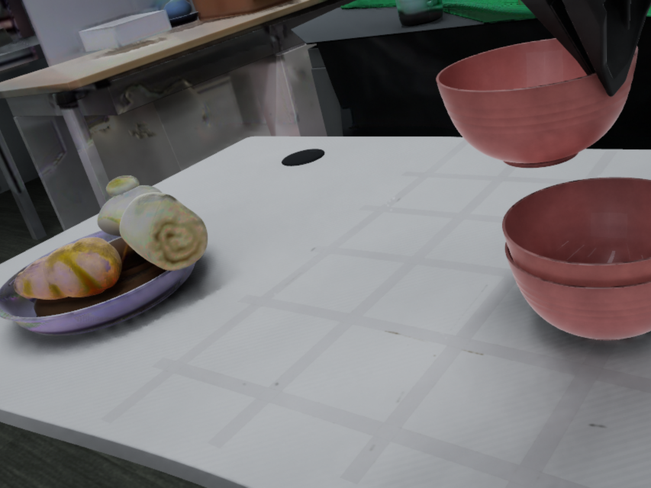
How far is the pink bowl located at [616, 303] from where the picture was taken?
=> 35.6 cm
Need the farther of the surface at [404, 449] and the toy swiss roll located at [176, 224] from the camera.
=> the toy swiss roll located at [176, 224]
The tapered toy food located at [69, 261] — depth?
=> 56.2 cm
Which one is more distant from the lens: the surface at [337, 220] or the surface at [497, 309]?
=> the surface at [337, 220]
